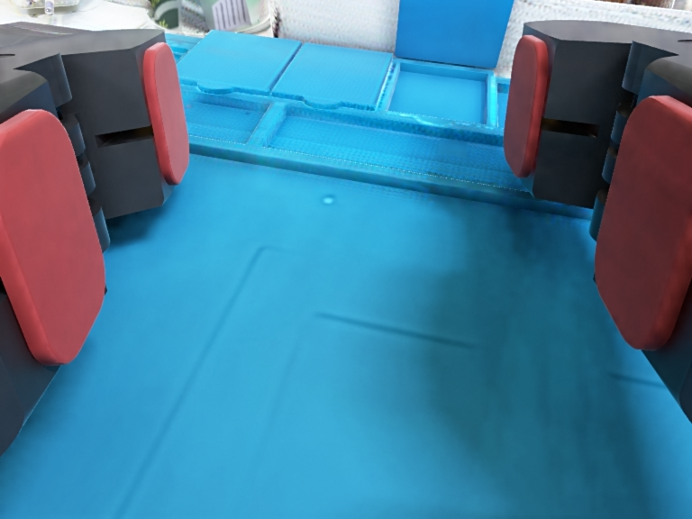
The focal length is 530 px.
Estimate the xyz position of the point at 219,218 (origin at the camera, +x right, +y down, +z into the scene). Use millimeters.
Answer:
(-38, -12, 158)

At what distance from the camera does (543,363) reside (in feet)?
0.409

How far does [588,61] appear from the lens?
0.379 ft

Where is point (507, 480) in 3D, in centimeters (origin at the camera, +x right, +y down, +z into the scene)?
(3.2, 4.4, 10.4)

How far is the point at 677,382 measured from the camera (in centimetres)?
7.0

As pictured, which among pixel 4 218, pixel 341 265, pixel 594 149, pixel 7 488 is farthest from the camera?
pixel 341 265

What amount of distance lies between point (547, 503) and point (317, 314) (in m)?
0.065

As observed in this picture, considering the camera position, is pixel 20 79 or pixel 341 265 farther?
pixel 341 265

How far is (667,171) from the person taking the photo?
0.227 feet

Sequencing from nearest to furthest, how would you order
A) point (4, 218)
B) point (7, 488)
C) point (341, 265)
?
point (4, 218), point (7, 488), point (341, 265)

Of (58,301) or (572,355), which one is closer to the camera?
(58,301)

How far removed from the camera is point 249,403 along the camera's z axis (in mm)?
114

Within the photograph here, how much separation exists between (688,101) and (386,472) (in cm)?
8.1

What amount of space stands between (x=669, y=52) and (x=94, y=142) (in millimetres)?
116

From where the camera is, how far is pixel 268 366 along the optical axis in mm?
121

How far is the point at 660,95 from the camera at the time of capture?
0.253 ft

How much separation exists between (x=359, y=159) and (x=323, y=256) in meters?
0.051

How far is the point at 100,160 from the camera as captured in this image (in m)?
0.122

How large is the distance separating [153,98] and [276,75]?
0.098 metres

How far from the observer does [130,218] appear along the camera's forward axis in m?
0.156

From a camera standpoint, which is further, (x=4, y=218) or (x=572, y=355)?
(x=572, y=355)

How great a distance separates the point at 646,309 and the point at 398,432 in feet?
0.185

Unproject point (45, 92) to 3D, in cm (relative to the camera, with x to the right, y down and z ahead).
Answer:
(-4.6, -2.6, 8.1)
